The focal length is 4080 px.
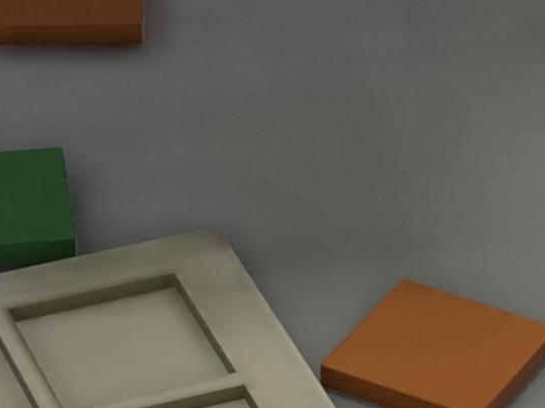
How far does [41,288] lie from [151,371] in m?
0.024

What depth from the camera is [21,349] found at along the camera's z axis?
575 mm

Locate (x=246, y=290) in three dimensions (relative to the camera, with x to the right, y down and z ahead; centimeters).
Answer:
(-0.4, 1.2, 58.7)

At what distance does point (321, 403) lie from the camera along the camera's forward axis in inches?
22.20

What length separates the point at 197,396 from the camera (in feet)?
1.856

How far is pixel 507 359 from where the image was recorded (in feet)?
1.885

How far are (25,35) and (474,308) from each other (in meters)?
0.104

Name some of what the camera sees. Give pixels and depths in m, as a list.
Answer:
- orange square tile (453, 350): 0.576 m

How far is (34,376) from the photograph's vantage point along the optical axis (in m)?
0.570

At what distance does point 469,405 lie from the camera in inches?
22.27

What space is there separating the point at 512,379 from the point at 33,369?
0.067 m

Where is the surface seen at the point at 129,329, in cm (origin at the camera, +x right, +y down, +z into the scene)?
(-2.0, 1.8, 58.3)

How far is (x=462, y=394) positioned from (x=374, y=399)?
1.3 centimetres

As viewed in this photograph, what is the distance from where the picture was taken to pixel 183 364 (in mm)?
576

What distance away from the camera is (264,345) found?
575 millimetres
